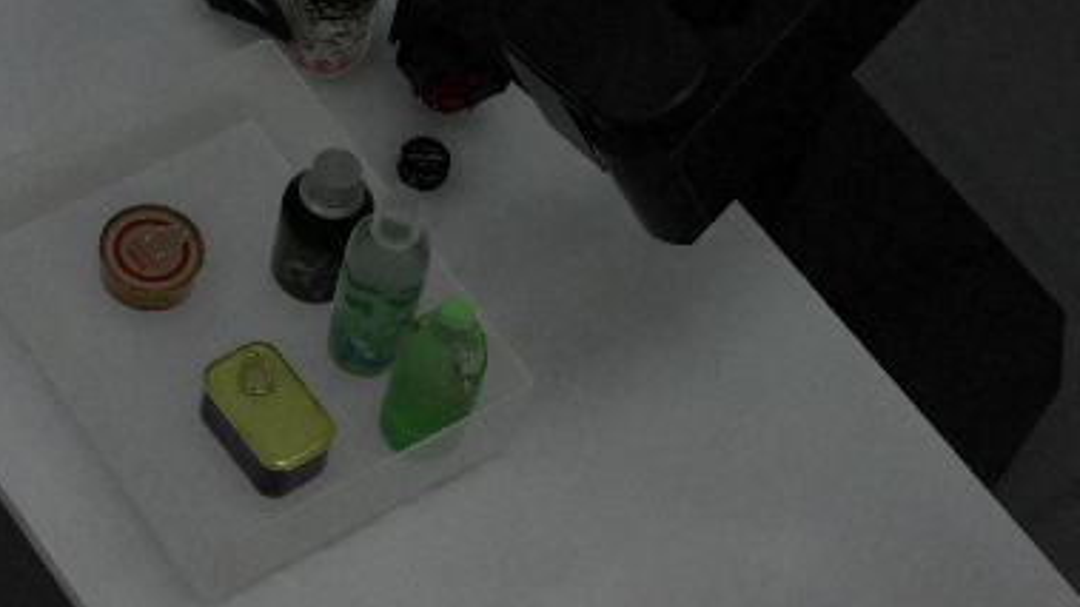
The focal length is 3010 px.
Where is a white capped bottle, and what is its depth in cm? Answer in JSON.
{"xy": [391, 263], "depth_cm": 200.6}
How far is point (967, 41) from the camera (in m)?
3.316
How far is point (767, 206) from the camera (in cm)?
266.9
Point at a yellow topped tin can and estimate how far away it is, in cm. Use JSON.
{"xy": [283, 428], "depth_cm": 205.1}
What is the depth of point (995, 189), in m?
3.216
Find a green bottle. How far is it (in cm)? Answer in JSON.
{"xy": [457, 357], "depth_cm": 199.5}
